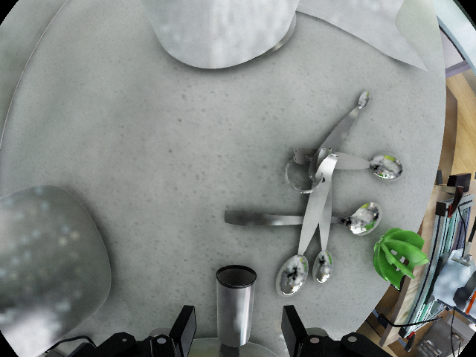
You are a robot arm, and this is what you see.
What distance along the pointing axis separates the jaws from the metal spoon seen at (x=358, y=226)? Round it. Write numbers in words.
Three centimetres

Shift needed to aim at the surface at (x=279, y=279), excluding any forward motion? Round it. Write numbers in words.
Right: four centimetres, then up: one centimetre

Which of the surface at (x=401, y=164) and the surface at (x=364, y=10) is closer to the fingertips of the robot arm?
The surface at (x=401, y=164)

